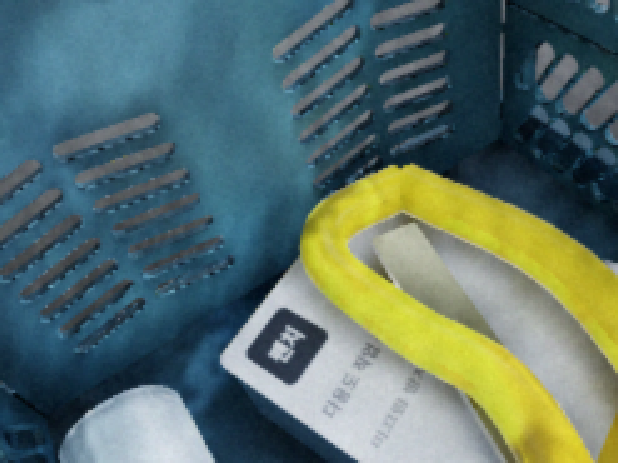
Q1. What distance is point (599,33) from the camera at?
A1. ~14.9cm.

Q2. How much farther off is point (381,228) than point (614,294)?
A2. ~3.9cm.

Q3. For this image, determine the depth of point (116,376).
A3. ~19.2cm.

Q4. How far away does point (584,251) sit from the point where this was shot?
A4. ~13.5cm.

